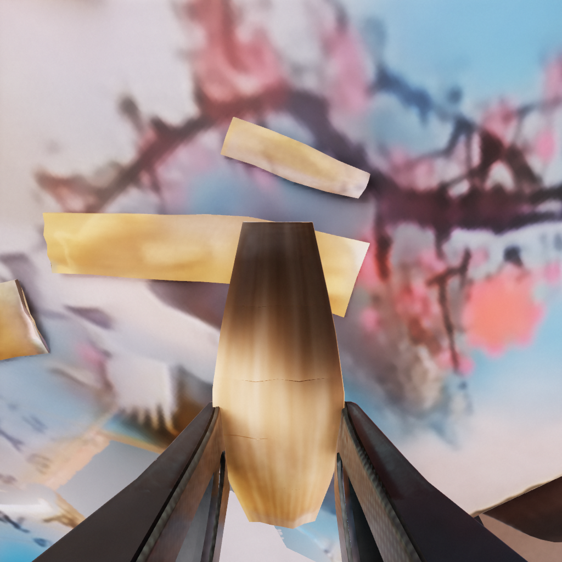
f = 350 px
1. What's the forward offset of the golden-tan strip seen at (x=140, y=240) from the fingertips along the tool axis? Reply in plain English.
Projected onto the approach axis, the distance from the fingertips to the golden-tan strip seen at (x=140, y=240) comes to 40 mm.
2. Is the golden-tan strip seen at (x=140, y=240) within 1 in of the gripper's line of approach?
No.
